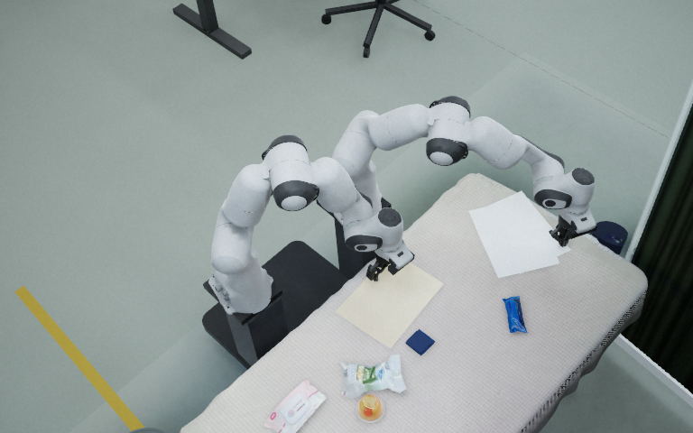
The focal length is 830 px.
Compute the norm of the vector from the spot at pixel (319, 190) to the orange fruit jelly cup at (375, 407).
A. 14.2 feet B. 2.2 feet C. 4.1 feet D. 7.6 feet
B. 2.2 feet
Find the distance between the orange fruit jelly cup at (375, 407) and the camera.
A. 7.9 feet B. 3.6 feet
A. 7.9 feet
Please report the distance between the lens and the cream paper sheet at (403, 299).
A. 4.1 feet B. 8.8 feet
B. 8.8 feet
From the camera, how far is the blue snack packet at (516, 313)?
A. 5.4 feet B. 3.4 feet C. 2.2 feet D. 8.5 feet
D. 8.5 feet
